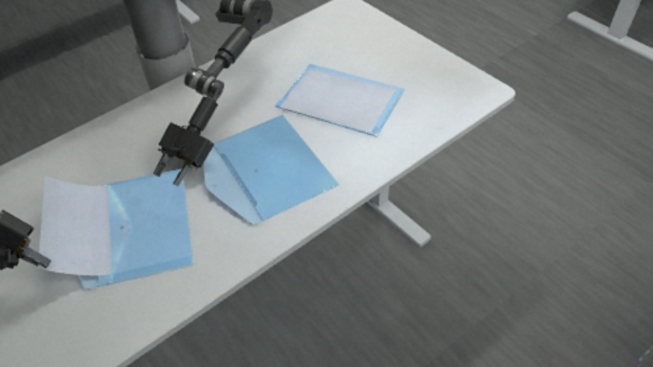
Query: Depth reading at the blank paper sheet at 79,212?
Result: roughly 1.50 m
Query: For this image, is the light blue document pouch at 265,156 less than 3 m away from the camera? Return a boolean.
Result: true
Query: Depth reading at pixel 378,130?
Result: roughly 1.70 m
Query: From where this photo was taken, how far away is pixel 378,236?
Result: roughly 2.39 m
